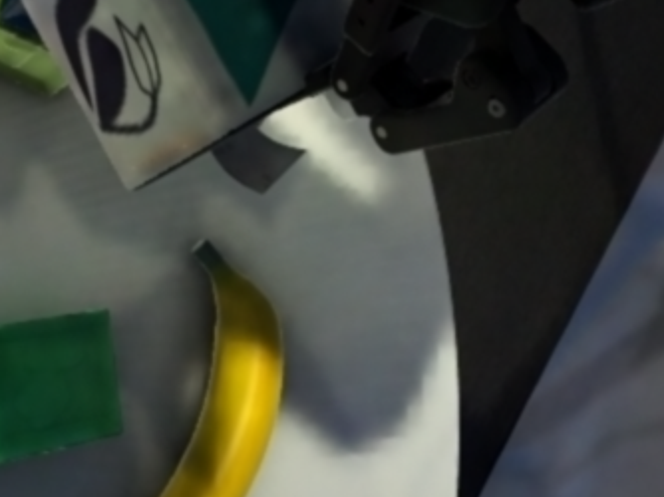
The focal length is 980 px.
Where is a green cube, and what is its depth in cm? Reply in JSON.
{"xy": [22, 404], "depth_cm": 39.6}
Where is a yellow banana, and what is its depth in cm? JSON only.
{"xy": [241, 440], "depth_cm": 46.3}
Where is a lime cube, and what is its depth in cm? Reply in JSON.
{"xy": [36, 66], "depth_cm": 45.7}
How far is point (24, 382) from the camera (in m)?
0.399
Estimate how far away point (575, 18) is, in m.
1.861
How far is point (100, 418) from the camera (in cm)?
41.4
